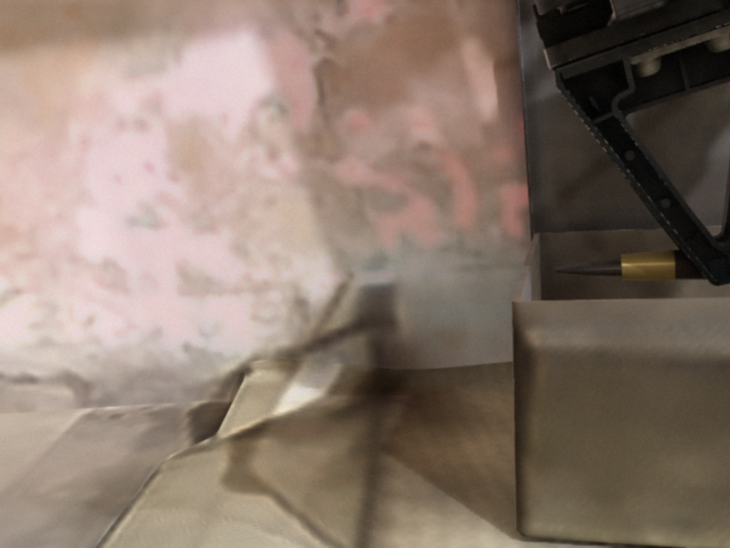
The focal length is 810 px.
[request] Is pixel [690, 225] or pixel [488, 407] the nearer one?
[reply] Pixel [690, 225] sits closer.
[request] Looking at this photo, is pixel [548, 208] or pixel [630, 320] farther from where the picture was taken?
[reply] Pixel [548, 208] is further away.
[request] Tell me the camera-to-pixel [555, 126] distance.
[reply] 335 mm.
